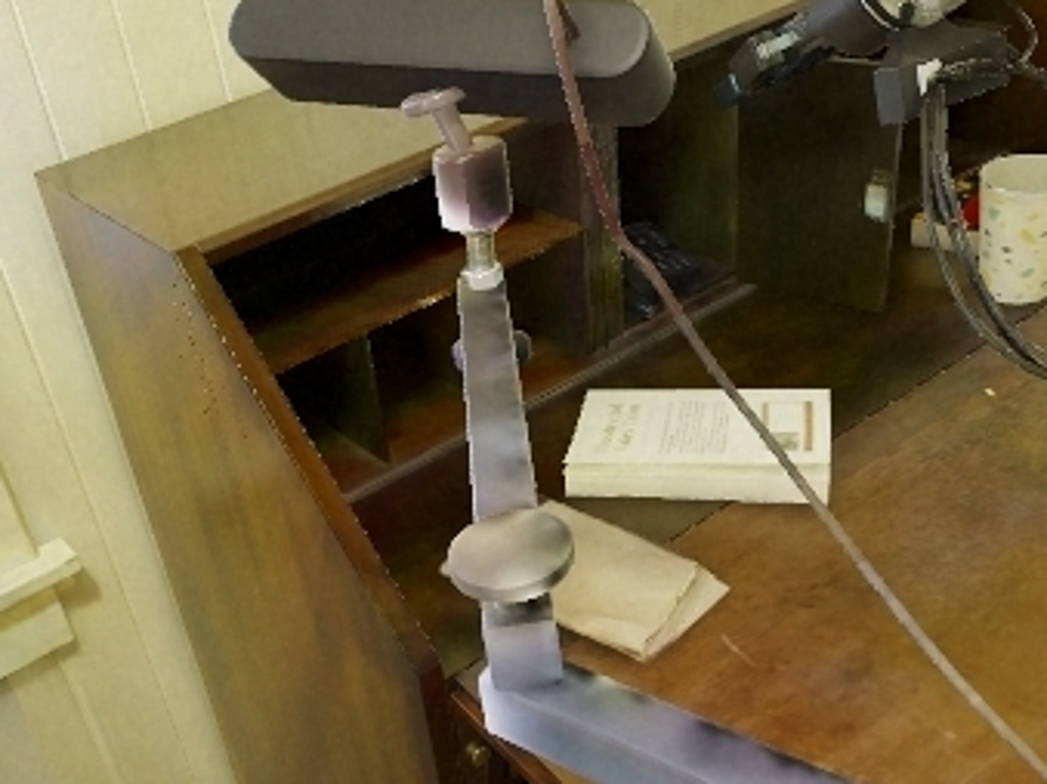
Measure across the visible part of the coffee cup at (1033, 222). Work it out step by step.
Physical size: about 13.2 cm
Endpoints: (1033, 154), (1033, 301)
Apparent size = 301 - 154 = 147 px
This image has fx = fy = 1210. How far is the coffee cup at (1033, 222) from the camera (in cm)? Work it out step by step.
Depth = focal length * physical size / apparent size = 1210 * 13.2 / 147 = 108.7 cm
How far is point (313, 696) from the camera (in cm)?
103.0
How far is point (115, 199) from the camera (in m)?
0.936
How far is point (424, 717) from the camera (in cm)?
83.1
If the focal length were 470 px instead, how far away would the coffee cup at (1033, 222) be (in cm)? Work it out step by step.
Depth = focal length * physical size / apparent size = 470 * 13.2 / 147 = 42.2 cm
